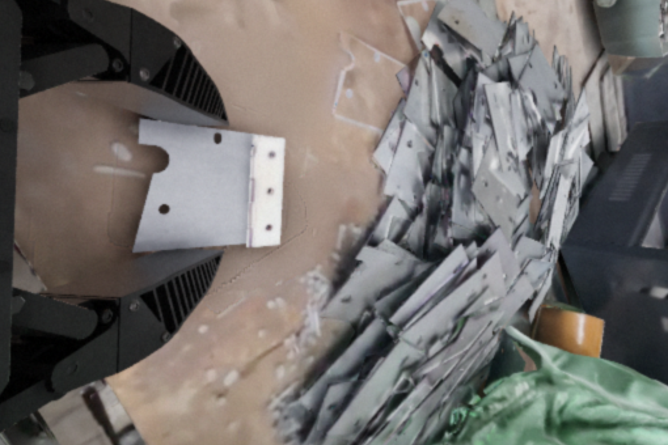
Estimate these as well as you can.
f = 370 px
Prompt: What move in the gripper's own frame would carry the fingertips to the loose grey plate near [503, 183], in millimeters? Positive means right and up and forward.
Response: [170, 1, 129]

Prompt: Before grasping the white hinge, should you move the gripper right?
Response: yes

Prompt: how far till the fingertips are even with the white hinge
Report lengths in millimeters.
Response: 23

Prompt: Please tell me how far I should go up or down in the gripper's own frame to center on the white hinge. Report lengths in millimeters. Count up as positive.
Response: -14

